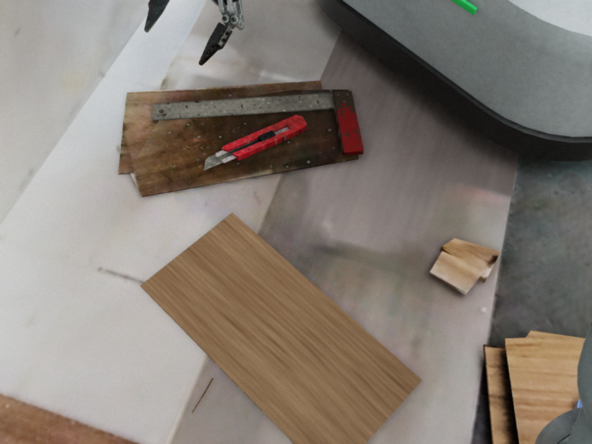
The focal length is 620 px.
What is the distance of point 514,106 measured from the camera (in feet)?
2.615

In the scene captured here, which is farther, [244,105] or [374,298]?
[244,105]

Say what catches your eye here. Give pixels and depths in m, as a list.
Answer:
- red utility knife [245,148]: 0.875 m
- small wood offcut [470,256]: 0.799 m
- grey metal square [344,118]: 0.910 m

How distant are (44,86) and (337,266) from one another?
45.4 centimetres

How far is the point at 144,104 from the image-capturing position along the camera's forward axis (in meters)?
0.929

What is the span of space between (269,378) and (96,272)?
260 mm

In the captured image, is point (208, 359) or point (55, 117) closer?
point (208, 359)

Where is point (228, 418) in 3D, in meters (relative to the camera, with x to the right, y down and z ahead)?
(-0.076, 0.219, 0.691)

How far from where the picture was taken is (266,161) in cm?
87.7

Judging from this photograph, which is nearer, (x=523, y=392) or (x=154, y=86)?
(x=523, y=392)

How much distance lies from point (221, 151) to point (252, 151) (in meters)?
0.044

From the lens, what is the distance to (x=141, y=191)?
844mm

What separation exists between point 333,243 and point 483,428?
0.286 metres

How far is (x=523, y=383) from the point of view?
2.261ft

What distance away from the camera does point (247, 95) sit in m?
0.946

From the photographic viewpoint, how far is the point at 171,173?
861 mm

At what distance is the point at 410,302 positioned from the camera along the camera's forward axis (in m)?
0.772

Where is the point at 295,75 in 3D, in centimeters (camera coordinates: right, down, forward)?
(-0.1, -23.0, 97.5)
